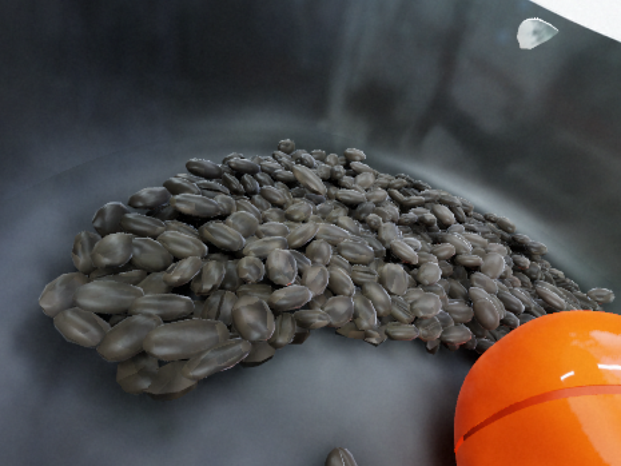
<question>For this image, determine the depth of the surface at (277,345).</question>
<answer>6.8 cm</answer>
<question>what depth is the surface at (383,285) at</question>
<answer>8.5 cm</answer>
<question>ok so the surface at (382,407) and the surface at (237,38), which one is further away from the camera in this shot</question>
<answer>The surface at (237,38)</answer>
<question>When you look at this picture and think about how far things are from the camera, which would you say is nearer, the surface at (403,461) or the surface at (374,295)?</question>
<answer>The surface at (403,461)</answer>
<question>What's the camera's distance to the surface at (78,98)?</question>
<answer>8.1 cm</answer>
